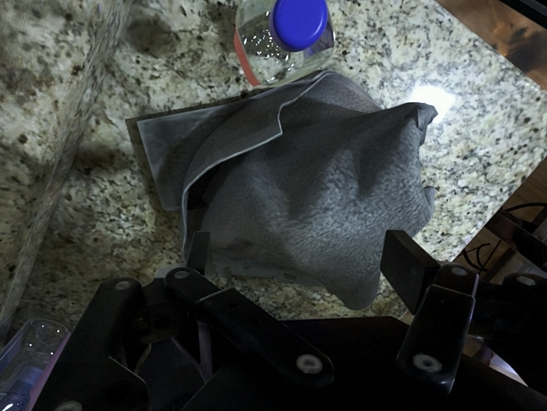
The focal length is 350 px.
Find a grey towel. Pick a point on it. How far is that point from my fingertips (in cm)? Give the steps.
Where the fingertips would meet: at (293, 239), depth ~ 17.4 cm
Grey towel: at (253, 188), depth ~ 27.6 cm
Forward = object depth - fingertip depth = 27.6 - 17.4 = 10.2 cm
Right of the fingertips ~ -1.6 cm
Down from the fingertips ~ -4.3 cm
Distance = sqrt(forward**2 + right**2 + down**2) = sqrt(10.2**2 + (-1.6)**2 + (-4.3)**2) = 11.2 cm
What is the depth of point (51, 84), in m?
0.258
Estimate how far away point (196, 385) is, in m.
0.425
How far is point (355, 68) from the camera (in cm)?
36.4
